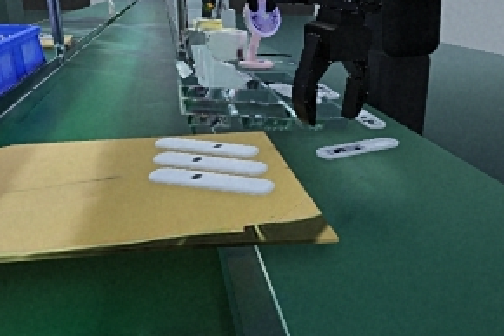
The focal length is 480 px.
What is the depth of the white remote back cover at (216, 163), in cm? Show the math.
Actual size ≈ 15.4 cm
Edges: (154, 157), (267, 169)
Size in the image = √((267 − 154)² + (169 − 157)²) = 114 px
Depth = focal length × actual size ÷ size in the image = 480 × 15.4 ÷ 114 = 64.8 cm
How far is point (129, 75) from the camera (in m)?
1.437
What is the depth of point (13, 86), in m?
1.065
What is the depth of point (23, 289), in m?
0.433
